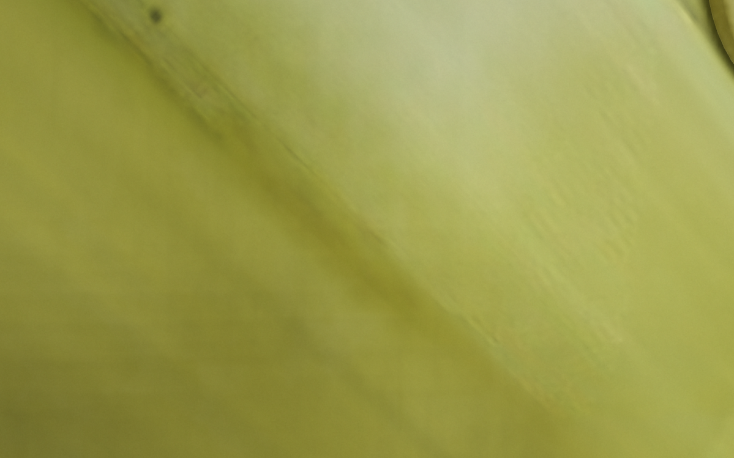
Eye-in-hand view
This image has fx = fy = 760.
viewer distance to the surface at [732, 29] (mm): 148
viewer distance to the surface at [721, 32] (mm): 153
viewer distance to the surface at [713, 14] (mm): 153
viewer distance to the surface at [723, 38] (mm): 154
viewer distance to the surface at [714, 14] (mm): 153
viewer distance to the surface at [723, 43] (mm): 155
